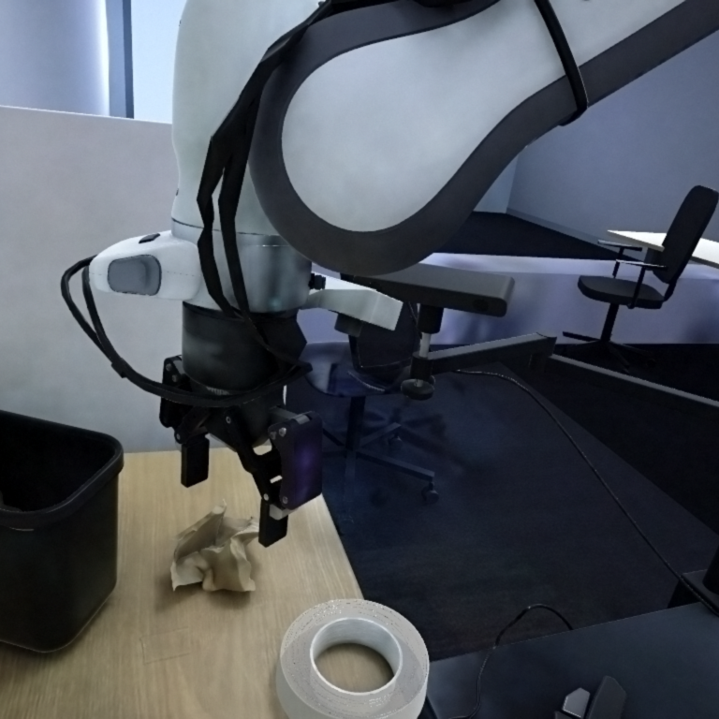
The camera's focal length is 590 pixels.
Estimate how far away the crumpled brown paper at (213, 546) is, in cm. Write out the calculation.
Real size ≈ 8.0 cm
Edges: (213, 509), (213, 590)
Size in pixels = 590 - 509 = 81 px
Distance = focal length * real size / size in pixels = 590 * 8.0 / 81 = 58.3 cm
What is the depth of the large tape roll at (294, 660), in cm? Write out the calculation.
Real size ≈ 13.1 cm
Edges: (279, 658), (428, 658)
Size in pixels = 428 - 279 = 149 px
Distance = focal length * real size / size in pixels = 590 * 13.1 / 149 = 51.9 cm
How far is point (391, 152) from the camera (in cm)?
21.3
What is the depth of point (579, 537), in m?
2.08
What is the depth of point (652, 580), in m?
1.92
